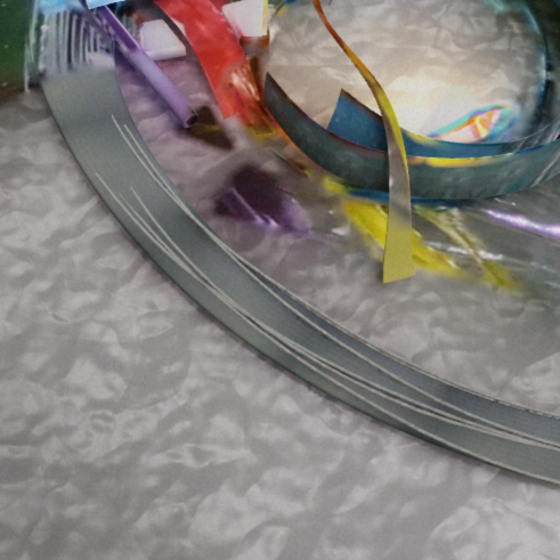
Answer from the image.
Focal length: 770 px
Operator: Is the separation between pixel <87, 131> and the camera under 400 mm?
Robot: Yes.
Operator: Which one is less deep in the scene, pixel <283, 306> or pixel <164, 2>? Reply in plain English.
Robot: Pixel <283, 306>, by the look of it.
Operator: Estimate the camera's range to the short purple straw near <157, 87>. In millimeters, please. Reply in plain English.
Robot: 254 mm, roughly.
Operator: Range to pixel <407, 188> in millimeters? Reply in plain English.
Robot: Maybe 228 mm.
